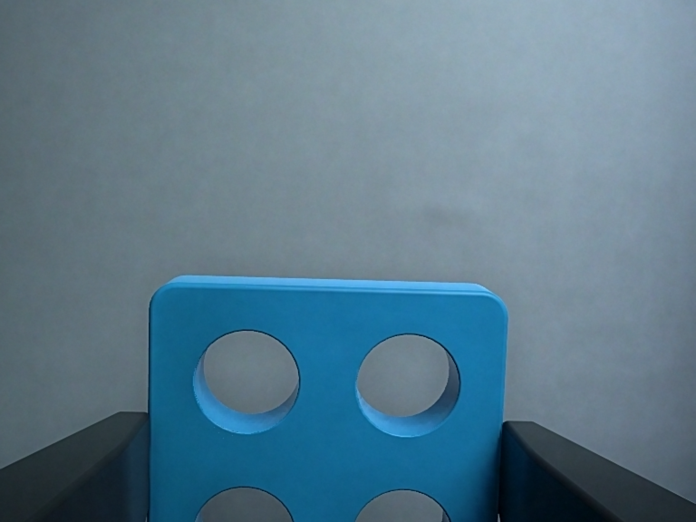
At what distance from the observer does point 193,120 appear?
6.13 inches

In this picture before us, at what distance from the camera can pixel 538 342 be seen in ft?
0.532

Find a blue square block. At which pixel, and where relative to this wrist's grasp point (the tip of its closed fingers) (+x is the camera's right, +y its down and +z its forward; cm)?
[191, 460], offset (-1.5, 0.0, -0.4)

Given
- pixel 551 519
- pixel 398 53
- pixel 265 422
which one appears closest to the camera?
pixel 551 519

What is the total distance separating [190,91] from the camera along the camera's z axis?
0.509ft

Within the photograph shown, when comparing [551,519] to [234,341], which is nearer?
[551,519]

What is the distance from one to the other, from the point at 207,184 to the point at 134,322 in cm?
3.0

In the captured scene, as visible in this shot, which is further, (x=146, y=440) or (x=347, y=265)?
(x=347, y=265)

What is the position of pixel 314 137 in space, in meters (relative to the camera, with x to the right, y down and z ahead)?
(-0.006, -0.023, 0.157)

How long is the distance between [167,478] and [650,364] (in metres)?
0.102

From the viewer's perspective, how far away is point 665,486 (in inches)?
6.54

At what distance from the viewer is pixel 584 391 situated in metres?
0.164

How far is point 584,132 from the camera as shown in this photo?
15.9 centimetres

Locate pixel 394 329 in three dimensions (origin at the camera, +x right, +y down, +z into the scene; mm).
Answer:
(6, 8, 103)

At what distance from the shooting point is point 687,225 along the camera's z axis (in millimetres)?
161

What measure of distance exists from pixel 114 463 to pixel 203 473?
0.019 metres

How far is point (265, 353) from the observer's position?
16.1 centimetres

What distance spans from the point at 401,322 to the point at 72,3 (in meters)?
0.093
